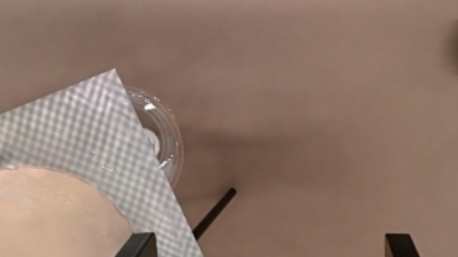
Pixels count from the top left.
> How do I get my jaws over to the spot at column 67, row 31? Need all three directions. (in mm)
left 129 mm, up 55 mm, forward 151 mm
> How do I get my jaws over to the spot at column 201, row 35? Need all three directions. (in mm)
left 50 mm, up 53 mm, forward 152 mm
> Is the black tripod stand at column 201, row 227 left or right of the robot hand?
left
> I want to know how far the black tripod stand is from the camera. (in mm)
265 mm
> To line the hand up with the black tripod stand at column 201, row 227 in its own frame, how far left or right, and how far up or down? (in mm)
left 41 mm, down 39 mm
